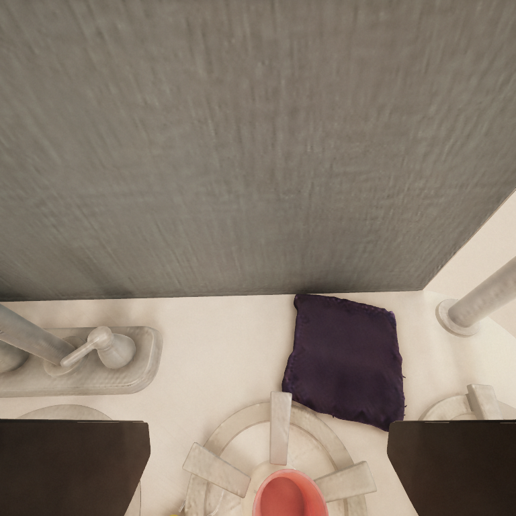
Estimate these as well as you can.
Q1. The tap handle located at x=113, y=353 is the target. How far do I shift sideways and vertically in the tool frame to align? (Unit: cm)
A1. Left 12.4 cm, down 5.5 cm

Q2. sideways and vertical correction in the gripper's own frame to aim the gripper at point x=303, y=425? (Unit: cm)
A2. Right 3.4 cm, down 11.0 cm

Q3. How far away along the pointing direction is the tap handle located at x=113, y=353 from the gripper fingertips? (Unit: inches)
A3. 5.5 in

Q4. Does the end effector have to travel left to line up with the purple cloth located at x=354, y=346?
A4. No

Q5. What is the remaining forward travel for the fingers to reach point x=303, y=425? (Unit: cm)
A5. 12.4 cm

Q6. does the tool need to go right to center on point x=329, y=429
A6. Yes

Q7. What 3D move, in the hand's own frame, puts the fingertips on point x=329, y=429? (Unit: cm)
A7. Right 5.5 cm, down 11.2 cm, forward 12.2 cm

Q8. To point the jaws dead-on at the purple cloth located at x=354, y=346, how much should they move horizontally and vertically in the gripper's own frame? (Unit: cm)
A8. Right 8.9 cm, down 6.6 cm

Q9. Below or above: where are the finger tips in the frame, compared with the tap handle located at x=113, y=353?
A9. Below

